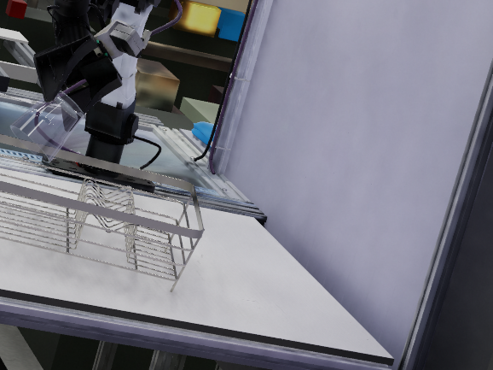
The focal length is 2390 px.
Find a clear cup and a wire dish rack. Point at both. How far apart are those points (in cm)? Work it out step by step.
Clear cup: at (41, 132), depth ≈ 363.5 cm
Wire dish rack: at (97, 209), depth ≈ 357.7 cm
Gap in the image plane ≈ 14.4 cm
Depth gap = 363.5 − 357.7 = 5.8 cm
Straight-line distance = √(gap in the image plane² + depth gap²) = √(14.4² + 5.8²) = 15.5 cm
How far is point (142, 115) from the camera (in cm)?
488.1
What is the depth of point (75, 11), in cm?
374.2
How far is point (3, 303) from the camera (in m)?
3.40
